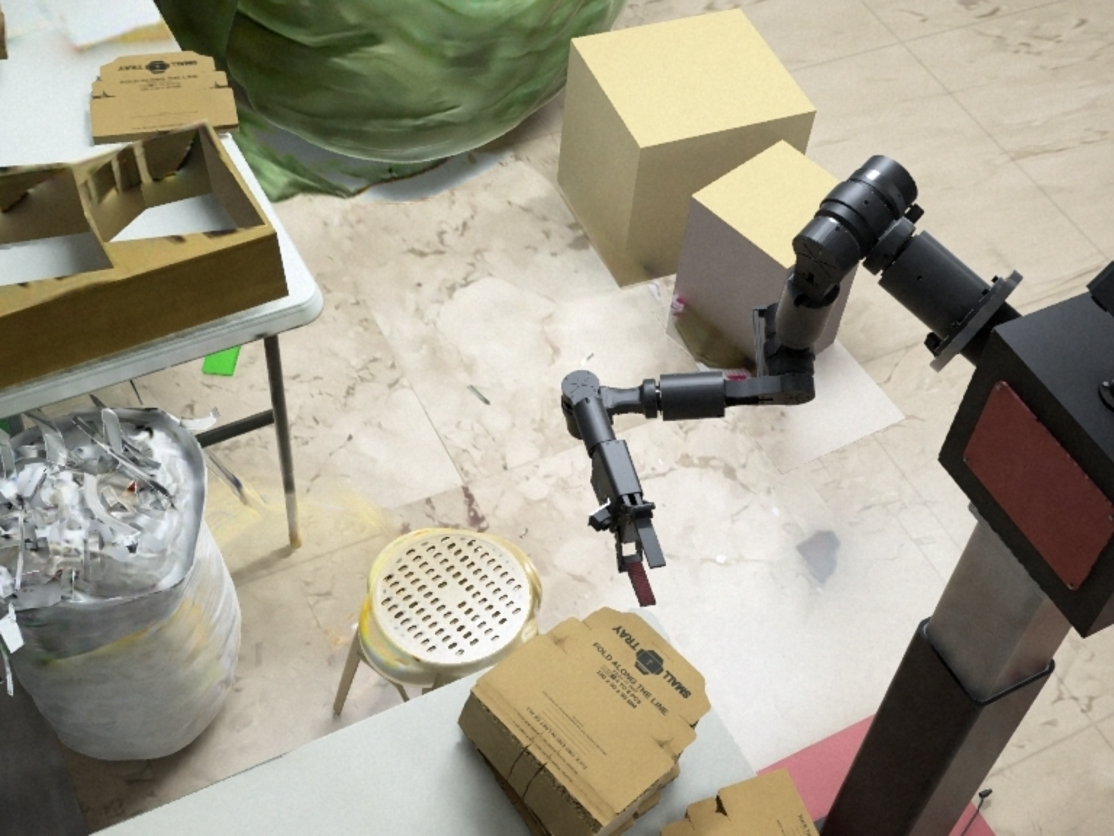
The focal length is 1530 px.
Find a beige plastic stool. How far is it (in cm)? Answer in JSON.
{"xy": [453, 665], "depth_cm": 250.8}
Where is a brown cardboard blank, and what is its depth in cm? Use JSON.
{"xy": [614, 720], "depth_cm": 197.0}
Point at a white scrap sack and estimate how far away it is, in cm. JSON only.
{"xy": [97, 558], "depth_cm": 232.0}
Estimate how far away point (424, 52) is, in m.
3.461
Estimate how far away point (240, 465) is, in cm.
325.2
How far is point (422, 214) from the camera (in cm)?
379.7
